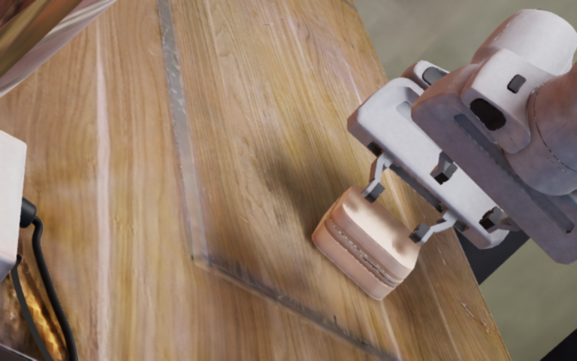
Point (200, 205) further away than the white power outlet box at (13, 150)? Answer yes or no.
yes
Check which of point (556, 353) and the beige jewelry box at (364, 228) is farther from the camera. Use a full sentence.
Looking at point (556, 353) and the beige jewelry box at (364, 228), the one further back is point (556, 353).
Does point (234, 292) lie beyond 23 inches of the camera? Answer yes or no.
yes
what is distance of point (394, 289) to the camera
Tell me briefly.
In camera coordinates, point (394, 289) has a depth of 47.2 inches.
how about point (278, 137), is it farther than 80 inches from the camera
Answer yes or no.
no
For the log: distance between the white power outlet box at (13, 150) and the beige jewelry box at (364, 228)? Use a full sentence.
The Euclidean distance from the white power outlet box at (13, 150) to the beige jewelry box at (364, 228) measures 17.3 inches.
